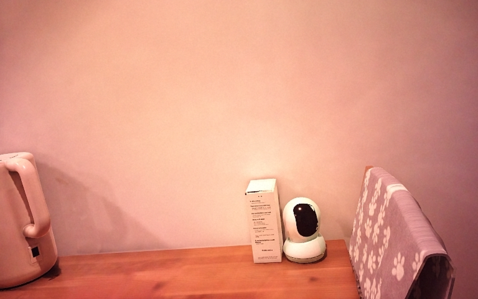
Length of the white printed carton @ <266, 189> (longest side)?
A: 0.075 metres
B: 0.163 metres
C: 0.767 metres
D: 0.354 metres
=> B
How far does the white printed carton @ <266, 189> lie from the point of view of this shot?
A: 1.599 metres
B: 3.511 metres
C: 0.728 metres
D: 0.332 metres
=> C
